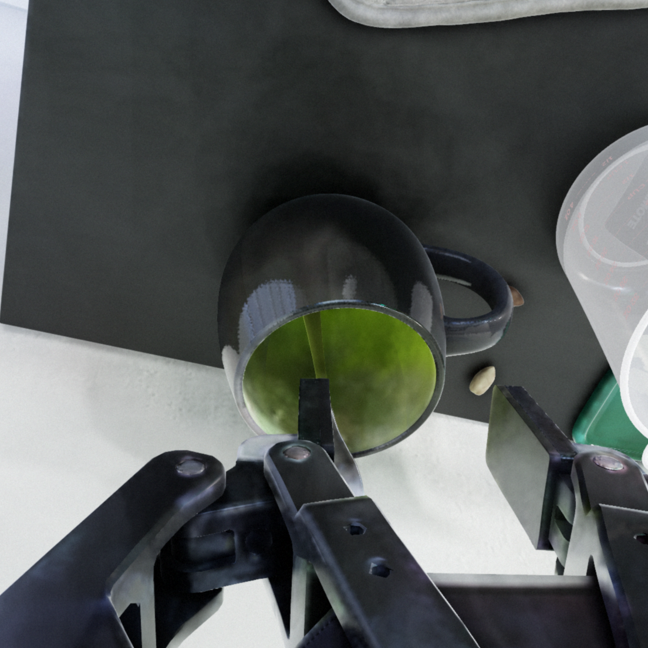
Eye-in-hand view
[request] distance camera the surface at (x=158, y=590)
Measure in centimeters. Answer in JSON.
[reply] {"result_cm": 11.9}
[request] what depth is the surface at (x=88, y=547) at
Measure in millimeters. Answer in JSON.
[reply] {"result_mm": 94}
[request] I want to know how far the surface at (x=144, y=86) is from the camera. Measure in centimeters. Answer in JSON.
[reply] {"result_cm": 30.8}
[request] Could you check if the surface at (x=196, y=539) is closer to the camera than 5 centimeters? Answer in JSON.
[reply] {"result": false}
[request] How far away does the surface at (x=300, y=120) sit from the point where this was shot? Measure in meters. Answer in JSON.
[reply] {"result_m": 0.324}
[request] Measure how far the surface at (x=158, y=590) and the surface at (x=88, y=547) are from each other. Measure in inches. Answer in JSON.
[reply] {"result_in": 1.2}
